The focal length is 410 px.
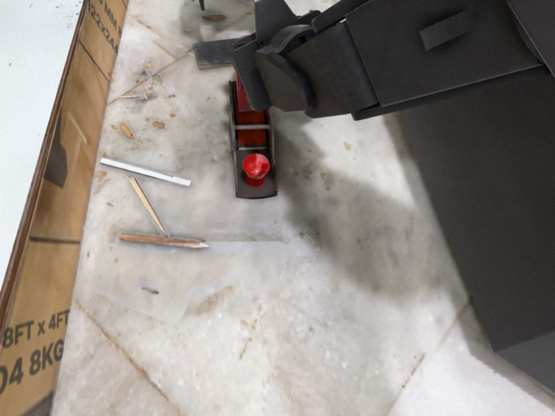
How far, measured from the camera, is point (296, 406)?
0.378 meters

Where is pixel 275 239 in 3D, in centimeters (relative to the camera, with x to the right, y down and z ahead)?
(-0.3, 3.5, 45.7)

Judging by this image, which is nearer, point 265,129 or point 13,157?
point 13,157

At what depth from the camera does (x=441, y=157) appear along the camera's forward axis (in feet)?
1.411

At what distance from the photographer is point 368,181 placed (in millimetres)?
506

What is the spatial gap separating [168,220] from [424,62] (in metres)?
0.320

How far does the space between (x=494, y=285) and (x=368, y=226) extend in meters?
0.147

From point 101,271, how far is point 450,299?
14.38 inches

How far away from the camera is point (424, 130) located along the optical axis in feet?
1.502

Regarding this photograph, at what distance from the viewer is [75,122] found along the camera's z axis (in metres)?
0.423

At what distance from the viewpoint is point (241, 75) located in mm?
404

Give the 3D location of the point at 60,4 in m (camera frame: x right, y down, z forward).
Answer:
(-0.239, -0.225, 0.456)

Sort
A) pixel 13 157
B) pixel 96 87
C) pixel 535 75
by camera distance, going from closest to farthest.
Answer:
pixel 535 75 → pixel 13 157 → pixel 96 87

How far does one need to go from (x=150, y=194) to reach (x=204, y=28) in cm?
29.2

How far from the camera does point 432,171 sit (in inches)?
17.74

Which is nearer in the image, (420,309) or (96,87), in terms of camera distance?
(420,309)

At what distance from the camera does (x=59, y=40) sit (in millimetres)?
429
